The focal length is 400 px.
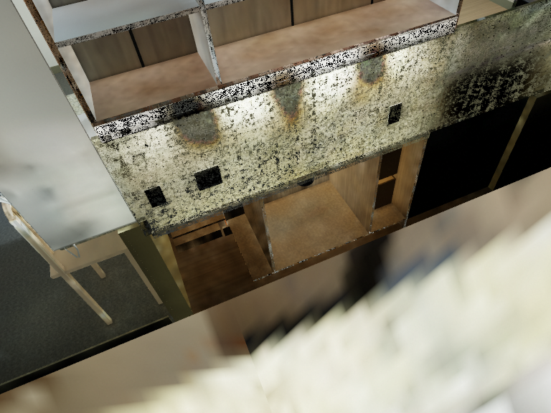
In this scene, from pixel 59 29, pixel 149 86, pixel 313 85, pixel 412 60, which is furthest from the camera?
pixel 412 60

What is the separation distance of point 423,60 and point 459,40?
0.630 feet

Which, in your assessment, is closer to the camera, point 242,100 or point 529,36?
point 242,100

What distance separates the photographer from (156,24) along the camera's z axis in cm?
156.0

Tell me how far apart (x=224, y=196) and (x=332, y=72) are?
0.771 meters

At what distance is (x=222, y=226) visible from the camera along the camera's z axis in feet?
9.936

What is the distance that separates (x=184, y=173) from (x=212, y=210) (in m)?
0.282

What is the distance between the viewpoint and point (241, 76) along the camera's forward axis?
154.3cm

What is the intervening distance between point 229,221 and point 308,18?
1.552m

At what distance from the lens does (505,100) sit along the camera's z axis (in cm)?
229.0

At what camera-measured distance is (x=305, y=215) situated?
288.3cm

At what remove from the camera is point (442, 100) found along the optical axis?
2.107 metres

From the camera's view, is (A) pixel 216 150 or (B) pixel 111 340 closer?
(A) pixel 216 150

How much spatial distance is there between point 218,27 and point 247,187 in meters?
0.737

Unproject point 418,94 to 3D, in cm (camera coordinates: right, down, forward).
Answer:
(72.0, -56.5, 200.3)

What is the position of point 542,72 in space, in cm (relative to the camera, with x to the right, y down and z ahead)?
(152.4, -76.7, 227.2)

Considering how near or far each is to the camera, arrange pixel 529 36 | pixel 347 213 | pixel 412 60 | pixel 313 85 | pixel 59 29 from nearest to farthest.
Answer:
pixel 59 29 → pixel 313 85 → pixel 412 60 → pixel 529 36 → pixel 347 213

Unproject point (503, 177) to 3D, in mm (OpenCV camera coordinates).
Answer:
(1677, -214, 2932)

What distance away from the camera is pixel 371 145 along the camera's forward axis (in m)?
2.139

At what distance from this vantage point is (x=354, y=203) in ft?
9.095

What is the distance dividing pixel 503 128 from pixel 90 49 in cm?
240.7

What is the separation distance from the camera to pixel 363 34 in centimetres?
167.7

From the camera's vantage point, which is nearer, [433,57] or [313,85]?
[313,85]
